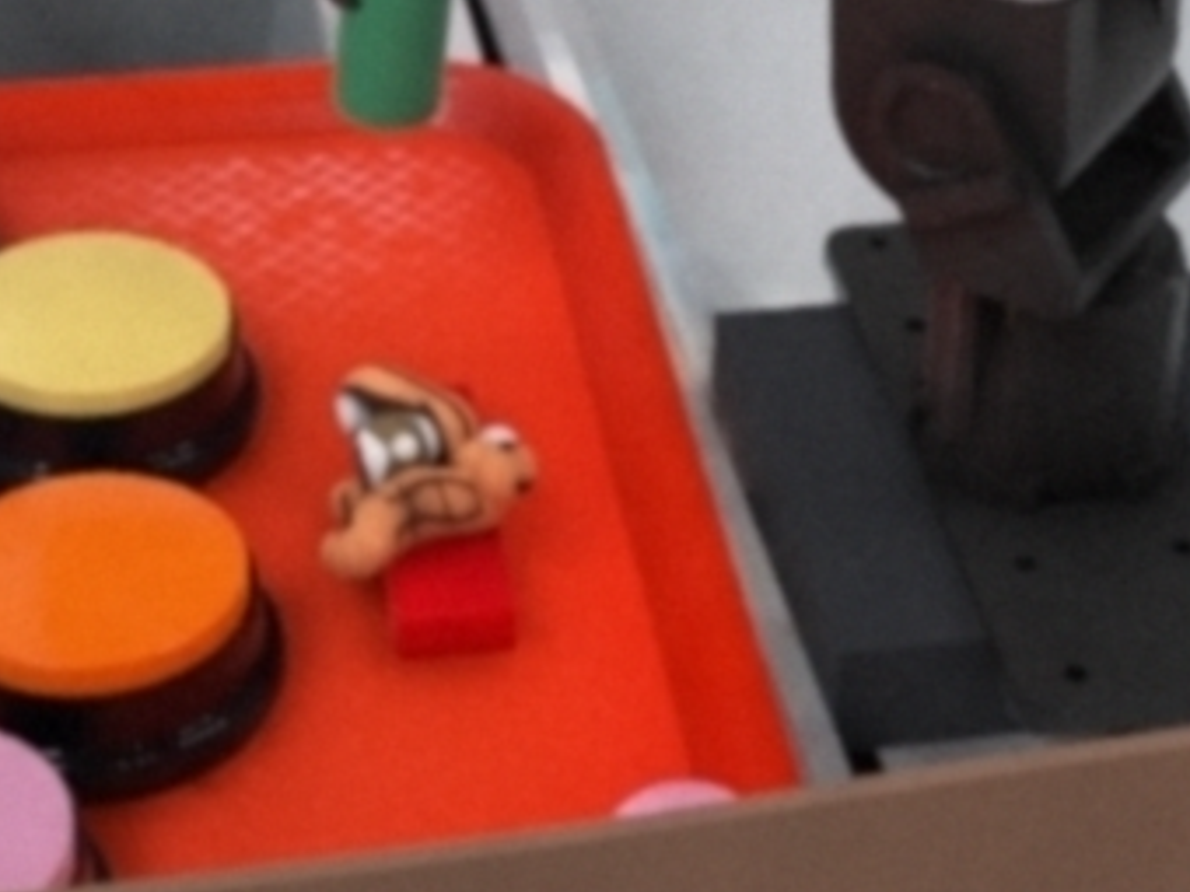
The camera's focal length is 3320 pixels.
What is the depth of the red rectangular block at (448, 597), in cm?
77.8
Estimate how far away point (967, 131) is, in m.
0.770
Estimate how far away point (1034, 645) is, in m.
0.772
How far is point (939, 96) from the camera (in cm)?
77.0
